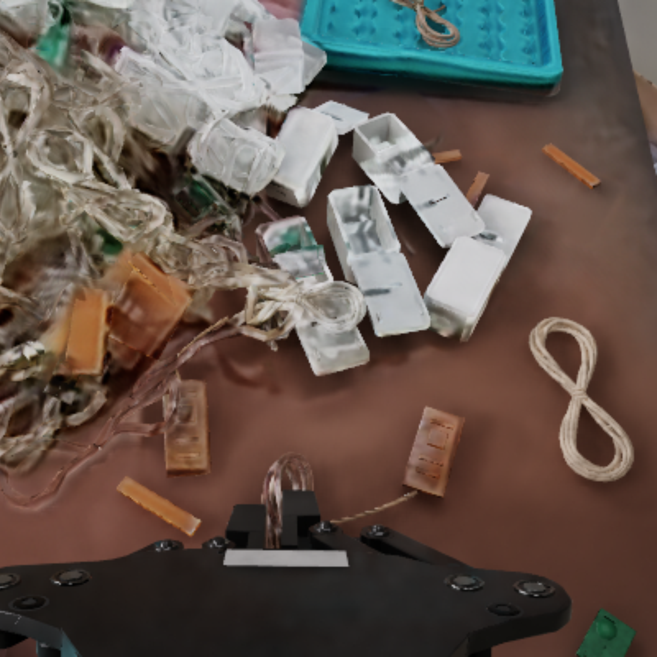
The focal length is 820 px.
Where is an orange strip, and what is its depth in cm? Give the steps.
Pixel: (133, 487)
Opposite edges: (120, 482), (196, 529)
Span in the image = √((196 − 120)² + (529 − 482)²) = 89 px
Physical span ≈ 2.3 cm
Depth = focal length × physical span ÷ span in the image = 820 × 2.3 ÷ 89 = 21.2 cm
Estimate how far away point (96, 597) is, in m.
0.118
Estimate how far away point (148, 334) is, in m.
0.210
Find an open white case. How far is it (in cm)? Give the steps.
Pixel: (367, 250)
Opposite edges: (344, 274), (398, 251)
Span in the image = √((398 − 344)² + (274 − 251)²) = 59 px
Physical span ≈ 1.7 cm
Depth = focal length × physical span ÷ span in the image = 820 × 1.7 ÷ 59 = 23.6 cm
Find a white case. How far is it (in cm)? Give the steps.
Pixel: (485, 257)
Opposite edges: (446, 253), (499, 279)
Span in the image = √((499 − 446)² + (279 − 253)²) = 59 px
Physical span ≈ 1.6 cm
Depth = focal length × physical span ÷ span in the image = 820 × 1.6 ÷ 59 = 22.2 cm
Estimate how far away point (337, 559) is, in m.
0.134
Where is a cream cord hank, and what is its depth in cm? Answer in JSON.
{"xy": [590, 468], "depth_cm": 20.1}
